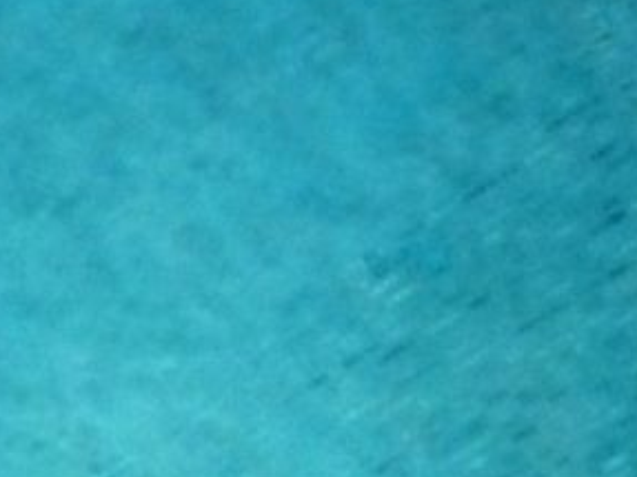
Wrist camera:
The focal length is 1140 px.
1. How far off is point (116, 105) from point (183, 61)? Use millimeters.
The distance is about 14 mm.
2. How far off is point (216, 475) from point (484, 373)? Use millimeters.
The distance is about 50 mm.
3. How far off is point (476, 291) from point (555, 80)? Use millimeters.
The distance is about 40 mm.
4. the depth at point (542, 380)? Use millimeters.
Its depth is about 198 mm.
